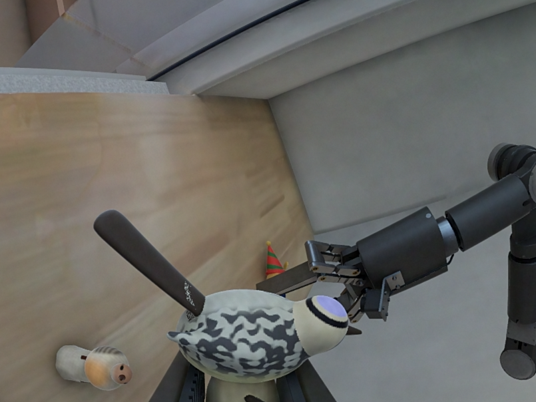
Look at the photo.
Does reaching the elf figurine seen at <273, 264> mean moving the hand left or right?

right

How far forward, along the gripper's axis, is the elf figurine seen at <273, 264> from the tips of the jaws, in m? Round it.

0.39 m

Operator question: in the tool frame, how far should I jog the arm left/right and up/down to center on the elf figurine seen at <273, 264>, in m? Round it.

right 0.05 m and down 0.03 m

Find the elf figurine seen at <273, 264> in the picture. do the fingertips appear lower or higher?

lower

